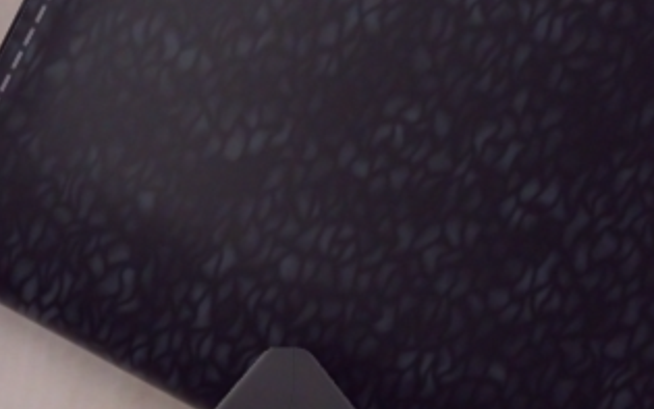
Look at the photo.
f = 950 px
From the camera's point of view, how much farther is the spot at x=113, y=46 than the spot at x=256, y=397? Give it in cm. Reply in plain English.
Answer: The front-to-back separation from the spot at x=256, y=397 back to the spot at x=113, y=46 is 2.2 centimeters.
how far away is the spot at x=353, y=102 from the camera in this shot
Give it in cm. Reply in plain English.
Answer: Along the camera's viewing axis, the spot at x=353, y=102 is 9.7 centimeters out.
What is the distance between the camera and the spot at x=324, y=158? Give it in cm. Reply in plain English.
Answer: The spot at x=324, y=158 lies at roughly 9.7 centimeters from the camera.
